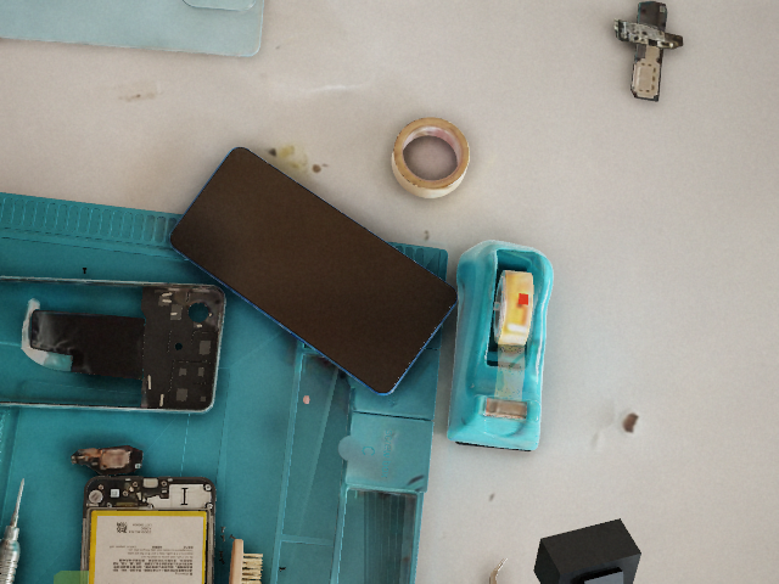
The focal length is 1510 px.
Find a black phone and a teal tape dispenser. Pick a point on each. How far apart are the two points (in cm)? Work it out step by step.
Black phone: at (298, 246), depth ≈ 89.3 cm
Teal tape dispenser: at (481, 404), depth ≈ 84.0 cm
Offset in the image plane ≈ 13.8 cm
Depth offset = 89.3 - 84.0 = 5.3 cm
Straight-line distance = √(offset in the image plane² + depth offset²) = √(13.8² + 5.3²) = 14.8 cm
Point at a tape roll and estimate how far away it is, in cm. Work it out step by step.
Pixel: (508, 309)
Edge pixels: (513, 271), (513, 337)
Size in pixels = 337 - 271 = 66 px
Actual size ≈ 3.7 cm
Distance = focal length × actual size / size in pixels = 1510 × 3.7 / 66 = 84.7 cm
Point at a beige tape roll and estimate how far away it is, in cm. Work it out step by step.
Pixel: (418, 128)
Edge pixels: (417, 195), (442, 119)
Size in pixels = √((442 - 417)² + (195 - 119)²) = 80 px
Actual size ≈ 4.9 cm
Distance = focal length × actual size / size in pixels = 1510 × 4.9 / 80 = 92.5 cm
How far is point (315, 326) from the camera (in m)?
0.881
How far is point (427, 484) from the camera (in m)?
0.870
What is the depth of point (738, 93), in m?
0.956
